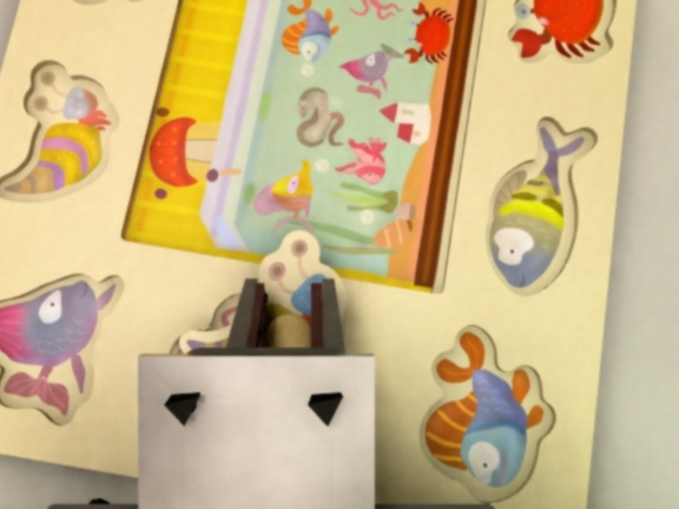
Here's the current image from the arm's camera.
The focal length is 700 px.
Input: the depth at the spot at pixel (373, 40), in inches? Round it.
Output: Approx. 10 inches.
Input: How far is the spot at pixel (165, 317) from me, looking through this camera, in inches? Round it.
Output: Approx. 9 inches.
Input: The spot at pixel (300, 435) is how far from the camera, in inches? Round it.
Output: Approx. 3 inches.
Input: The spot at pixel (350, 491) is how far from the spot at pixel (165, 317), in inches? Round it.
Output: Approx. 6 inches.
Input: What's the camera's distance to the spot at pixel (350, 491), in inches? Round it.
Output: Approx. 3 inches.
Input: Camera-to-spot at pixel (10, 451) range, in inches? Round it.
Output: Approx. 9 inches.
